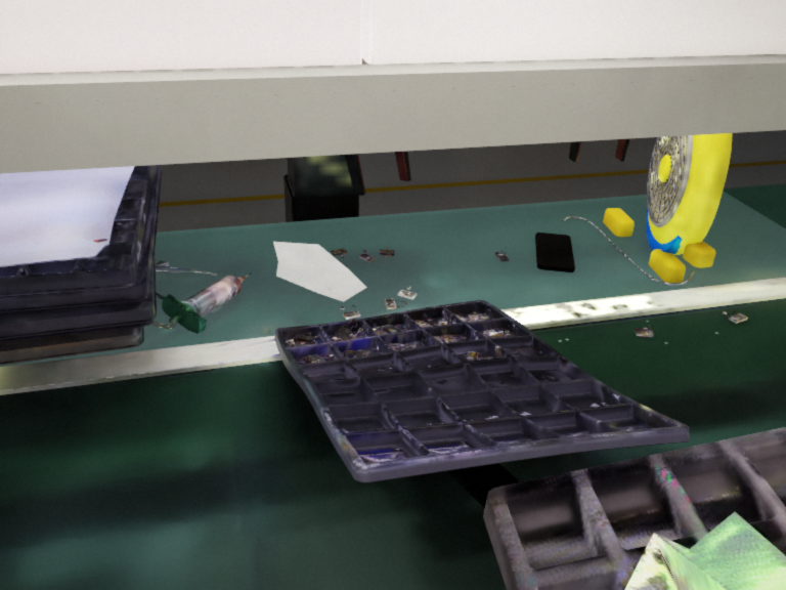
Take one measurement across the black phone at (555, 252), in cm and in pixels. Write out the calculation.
True size ≈ 7.6 cm
Endpoints: (536, 252), (572, 252)
Size in pixels = 572 − 536 = 36 px
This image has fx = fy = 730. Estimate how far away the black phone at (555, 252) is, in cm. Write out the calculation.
Distance from the camera = focal length × true size ÷ size in pixels = 730 × 7.6 ÷ 36 = 154.1 cm
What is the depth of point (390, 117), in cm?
60.3
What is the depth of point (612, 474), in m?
0.787
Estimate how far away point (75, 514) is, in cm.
87.6
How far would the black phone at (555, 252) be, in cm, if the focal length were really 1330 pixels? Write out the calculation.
Distance from the camera = focal length × true size ÷ size in pixels = 1330 × 7.6 ÷ 36 = 280.8 cm
